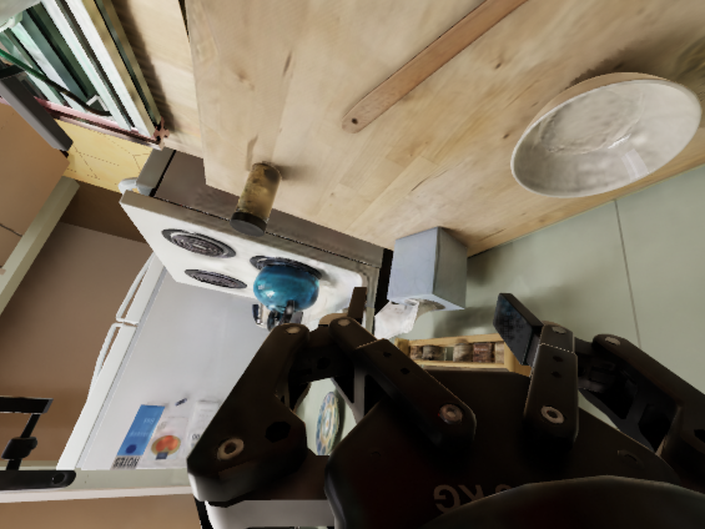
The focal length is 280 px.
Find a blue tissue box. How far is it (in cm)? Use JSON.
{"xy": [429, 272], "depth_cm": 50.8}
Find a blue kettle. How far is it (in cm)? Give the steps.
Position in the image: (295, 281)
Edge pixels: (269, 265), (304, 310)
Span in the image = √((304 − 269)² + (310 − 265)²) = 57 px
Actual span ≈ 17.0 cm
Distance from the camera = focal length × actual span / span in the image = 280 × 17.0 / 57 = 83.5 cm
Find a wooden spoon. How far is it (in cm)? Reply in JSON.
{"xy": [466, 34], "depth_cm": 23.3}
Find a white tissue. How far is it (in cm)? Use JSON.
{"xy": [394, 325], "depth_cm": 57.2}
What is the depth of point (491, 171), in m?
0.385
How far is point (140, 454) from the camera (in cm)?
110.3
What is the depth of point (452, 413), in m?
0.068
